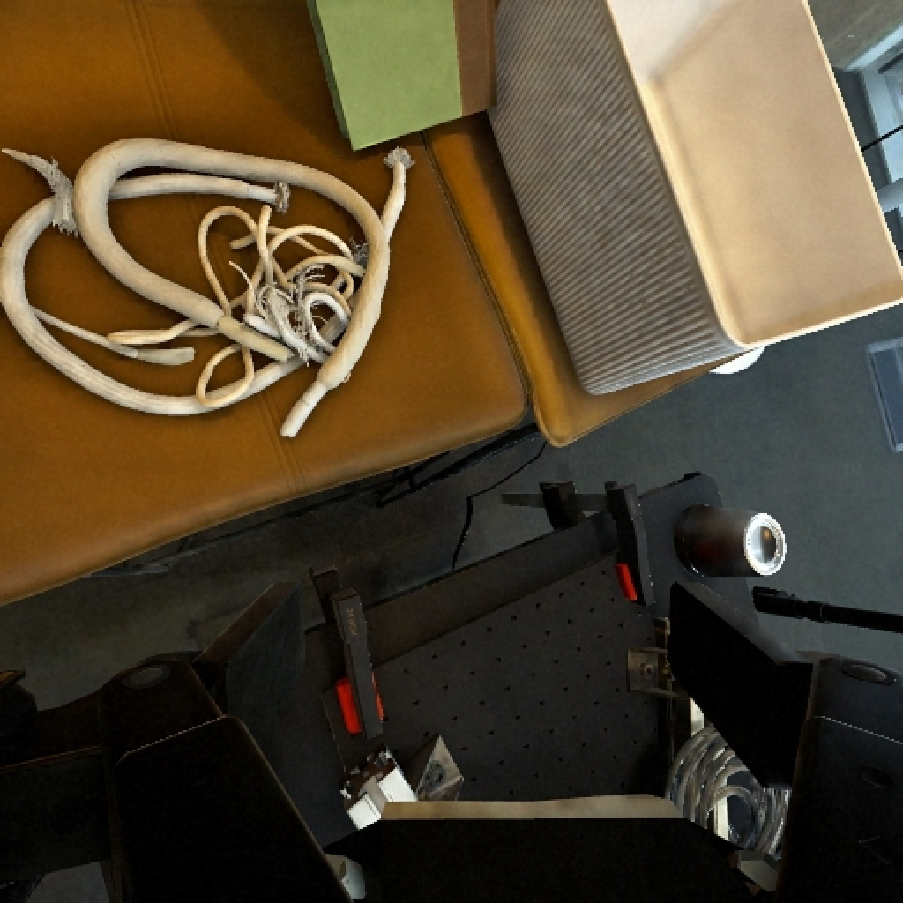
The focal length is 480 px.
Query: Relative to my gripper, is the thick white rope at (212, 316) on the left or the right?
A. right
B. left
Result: B.
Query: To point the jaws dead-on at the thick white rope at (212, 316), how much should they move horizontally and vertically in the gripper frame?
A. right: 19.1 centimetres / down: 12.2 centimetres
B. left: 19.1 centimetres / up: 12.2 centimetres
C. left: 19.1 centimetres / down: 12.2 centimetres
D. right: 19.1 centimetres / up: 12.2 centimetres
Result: B.
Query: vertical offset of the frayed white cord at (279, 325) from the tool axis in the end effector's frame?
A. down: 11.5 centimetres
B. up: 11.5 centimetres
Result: B.
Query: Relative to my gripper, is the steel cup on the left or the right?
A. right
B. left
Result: A.
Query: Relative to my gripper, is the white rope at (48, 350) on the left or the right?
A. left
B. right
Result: A.
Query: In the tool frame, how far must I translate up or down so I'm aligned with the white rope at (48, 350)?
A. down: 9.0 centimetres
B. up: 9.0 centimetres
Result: B.
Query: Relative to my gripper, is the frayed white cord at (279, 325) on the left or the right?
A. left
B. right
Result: A.
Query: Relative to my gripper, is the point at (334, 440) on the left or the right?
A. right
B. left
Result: B.
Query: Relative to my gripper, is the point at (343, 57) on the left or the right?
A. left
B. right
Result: A.
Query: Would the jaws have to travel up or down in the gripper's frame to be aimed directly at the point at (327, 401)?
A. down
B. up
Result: B.
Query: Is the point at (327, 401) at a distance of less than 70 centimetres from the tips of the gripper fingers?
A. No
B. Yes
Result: B.
